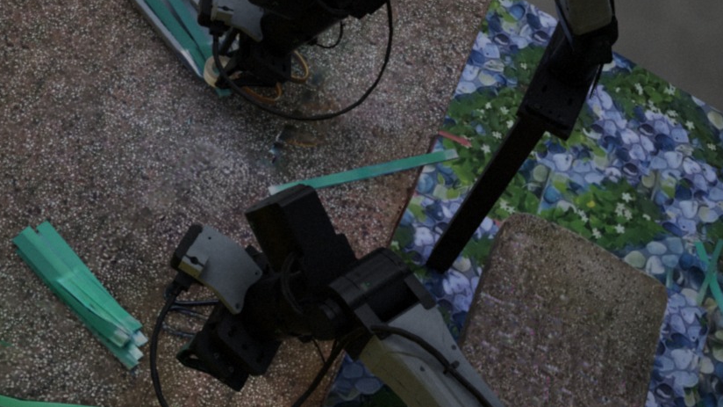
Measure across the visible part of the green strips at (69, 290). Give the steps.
Physical size ≈ 19.0 cm
Edge pixels: (14, 237), (124, 344)
Size in pixels = √((124 - 14)² + (344 - 237)²) = 153 px
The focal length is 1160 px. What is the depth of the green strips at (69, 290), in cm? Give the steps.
Depth = focal length · physical size / size in pixels = 1160 · 19.0 / 153 = 144.1 cm
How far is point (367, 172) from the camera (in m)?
1.54
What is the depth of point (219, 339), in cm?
104.3
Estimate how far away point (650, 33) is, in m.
2.62
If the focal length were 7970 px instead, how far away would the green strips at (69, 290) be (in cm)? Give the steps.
Depth = focal length · physical size / size in pixels = 7970 · 19.0 / 153 = 989.7 cm
